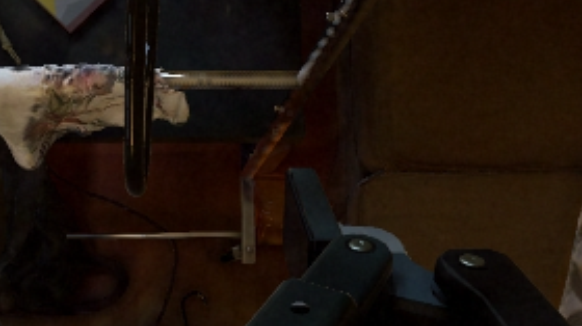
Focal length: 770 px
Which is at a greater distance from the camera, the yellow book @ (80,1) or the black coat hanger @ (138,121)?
The yellow book.
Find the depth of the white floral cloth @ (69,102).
87.1 centimetres.
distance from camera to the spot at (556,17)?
140.5 centimetres.
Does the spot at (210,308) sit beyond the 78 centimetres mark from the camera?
Yep.
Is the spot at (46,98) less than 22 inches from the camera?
Nope.
